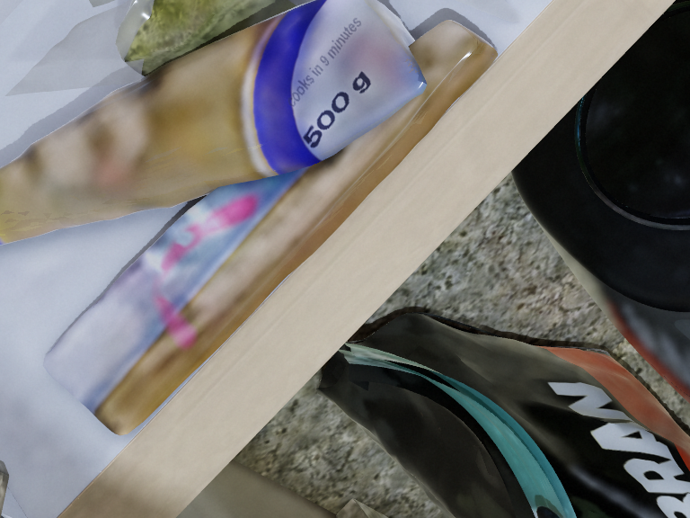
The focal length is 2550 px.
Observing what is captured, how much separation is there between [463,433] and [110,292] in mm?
377

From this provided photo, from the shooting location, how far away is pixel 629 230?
1533mm

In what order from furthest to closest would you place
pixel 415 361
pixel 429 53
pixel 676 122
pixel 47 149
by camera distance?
pixel 415 361 > pixel 676 122 > pixel 47 149 > pixel 429 53

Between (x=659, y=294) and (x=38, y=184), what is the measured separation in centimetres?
40.5

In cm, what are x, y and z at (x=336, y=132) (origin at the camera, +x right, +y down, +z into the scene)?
(-0.4, -6.0, 121.3)

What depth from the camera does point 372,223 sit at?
4.060 feet

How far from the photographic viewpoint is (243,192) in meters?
1.246

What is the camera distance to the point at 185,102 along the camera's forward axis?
1.253 metres

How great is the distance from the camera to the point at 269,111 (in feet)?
4.023

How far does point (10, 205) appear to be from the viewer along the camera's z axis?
1317mm

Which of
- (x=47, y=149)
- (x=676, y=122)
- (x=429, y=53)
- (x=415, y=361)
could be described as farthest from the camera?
(x=415, y=361)

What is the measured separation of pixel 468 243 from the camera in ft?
5.700

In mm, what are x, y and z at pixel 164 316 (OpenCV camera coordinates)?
(-88, 28, 1249)

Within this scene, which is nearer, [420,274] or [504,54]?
[504,54]

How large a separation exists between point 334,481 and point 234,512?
185 millimetres

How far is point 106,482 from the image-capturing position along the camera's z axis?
4.119 ft

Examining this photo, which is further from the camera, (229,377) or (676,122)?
(676,122)

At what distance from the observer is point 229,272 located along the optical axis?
1.234 metres

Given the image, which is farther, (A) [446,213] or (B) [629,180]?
(B) [629,180]

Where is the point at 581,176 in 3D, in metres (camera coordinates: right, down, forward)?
(0.145, -0.050, 1.567)

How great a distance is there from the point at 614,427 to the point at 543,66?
0.515 metres

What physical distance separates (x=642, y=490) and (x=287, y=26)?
536 millimetres

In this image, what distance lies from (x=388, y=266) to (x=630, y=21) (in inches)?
6.64
